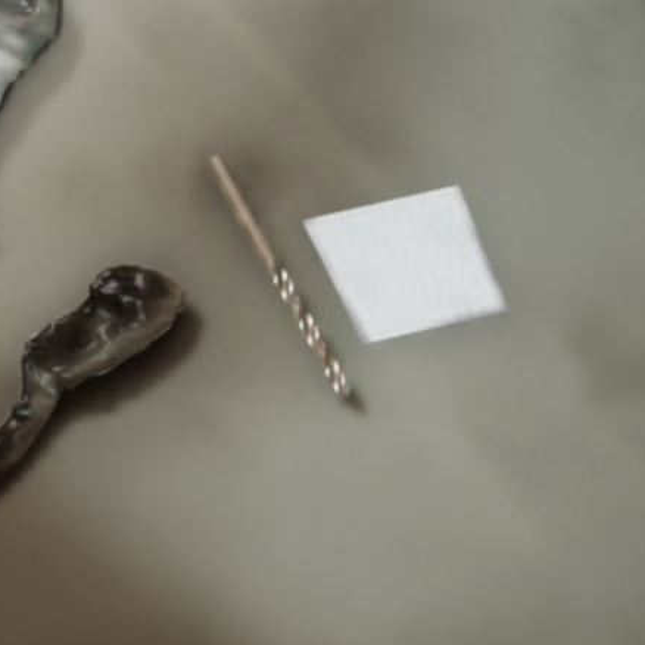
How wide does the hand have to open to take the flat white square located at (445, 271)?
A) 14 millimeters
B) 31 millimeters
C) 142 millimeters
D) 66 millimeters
B) 31 millimeters

